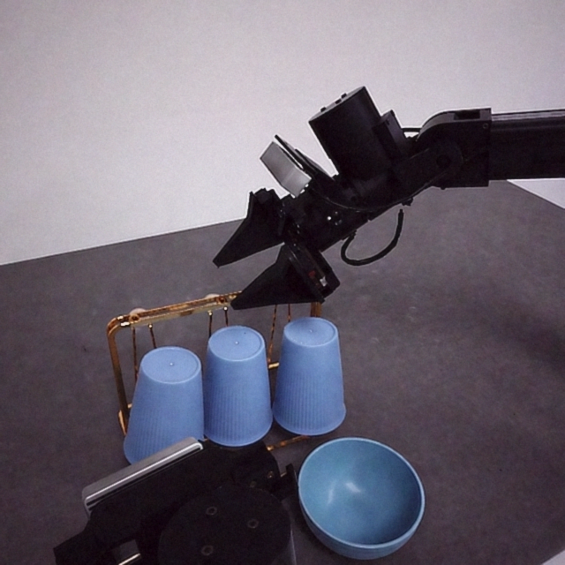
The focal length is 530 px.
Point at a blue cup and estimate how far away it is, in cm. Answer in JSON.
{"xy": [229, 397], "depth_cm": 53.0}
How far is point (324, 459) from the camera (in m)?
0.55
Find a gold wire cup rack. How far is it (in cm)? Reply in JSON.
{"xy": [143, 320], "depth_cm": 51.5}
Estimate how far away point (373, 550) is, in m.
0.45
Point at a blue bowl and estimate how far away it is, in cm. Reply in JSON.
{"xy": [343, 483], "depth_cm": 55.7}
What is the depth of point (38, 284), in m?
0.86
